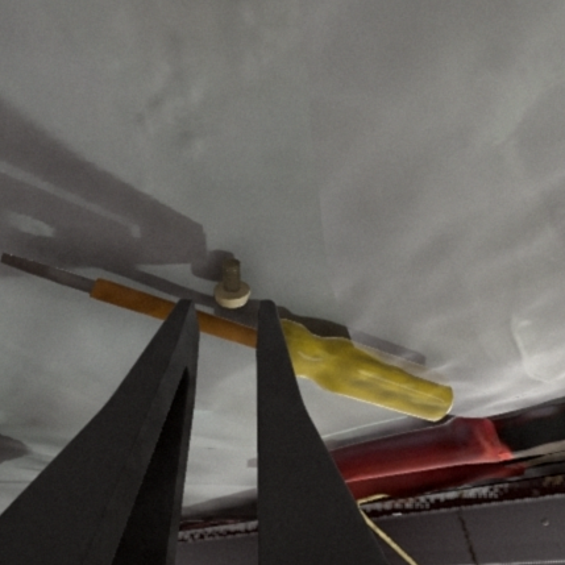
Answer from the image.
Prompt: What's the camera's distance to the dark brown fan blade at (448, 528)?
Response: Around 27.1 cm

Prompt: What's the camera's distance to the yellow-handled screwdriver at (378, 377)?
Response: Around 14.4 cm

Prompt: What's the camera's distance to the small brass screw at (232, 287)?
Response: Around 12.1 cm

